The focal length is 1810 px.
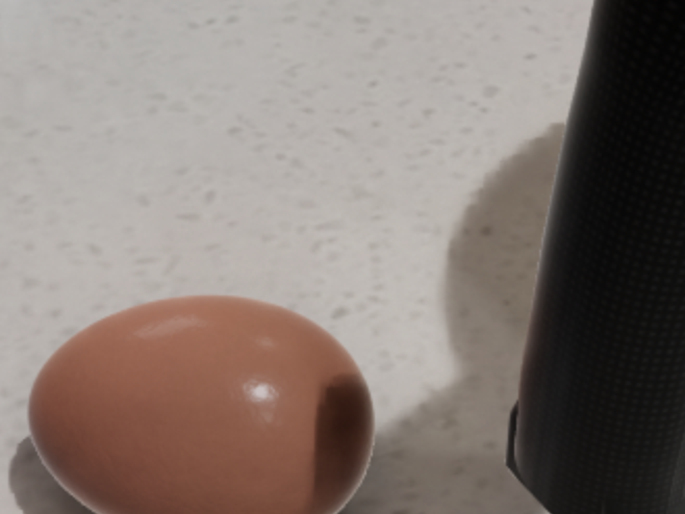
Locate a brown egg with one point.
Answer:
(194, 402)

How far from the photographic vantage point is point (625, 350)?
211 millimetres

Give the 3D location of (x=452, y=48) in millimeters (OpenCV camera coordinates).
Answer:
(26, -49, 429)

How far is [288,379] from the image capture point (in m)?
0.300

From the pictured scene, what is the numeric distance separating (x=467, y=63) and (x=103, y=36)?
0.281 ft

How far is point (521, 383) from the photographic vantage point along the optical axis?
0.234 meters

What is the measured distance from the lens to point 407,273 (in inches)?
14.79

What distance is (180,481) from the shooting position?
298 millimetres

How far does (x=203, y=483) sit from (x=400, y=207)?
0.110m

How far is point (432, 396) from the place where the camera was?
35.2 centimetres

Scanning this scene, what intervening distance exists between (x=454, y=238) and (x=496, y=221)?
0.010 meters

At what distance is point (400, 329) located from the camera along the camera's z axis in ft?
1.196

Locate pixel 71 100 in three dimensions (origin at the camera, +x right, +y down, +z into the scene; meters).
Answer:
(-0.061, -0.035, 0.417)

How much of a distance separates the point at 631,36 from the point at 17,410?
7.49 inches

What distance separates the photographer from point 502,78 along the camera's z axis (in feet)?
1.380
